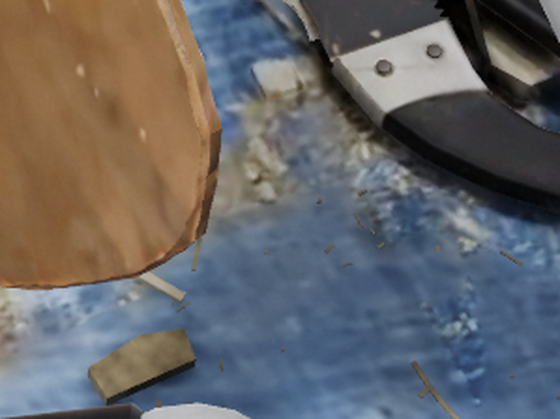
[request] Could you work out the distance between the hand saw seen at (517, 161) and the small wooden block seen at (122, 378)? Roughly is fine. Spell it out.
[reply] twenty-five centimetres
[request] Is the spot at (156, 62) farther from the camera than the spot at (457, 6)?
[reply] no
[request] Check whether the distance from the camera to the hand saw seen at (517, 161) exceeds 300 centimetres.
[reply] no
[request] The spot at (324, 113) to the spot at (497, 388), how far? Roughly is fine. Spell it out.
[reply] nineteen centimetres
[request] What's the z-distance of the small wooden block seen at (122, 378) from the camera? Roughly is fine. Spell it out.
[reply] one hundred eighty-six centimetres
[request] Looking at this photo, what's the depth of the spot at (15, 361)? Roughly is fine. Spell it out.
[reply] one hundred eighty-seven centimetres
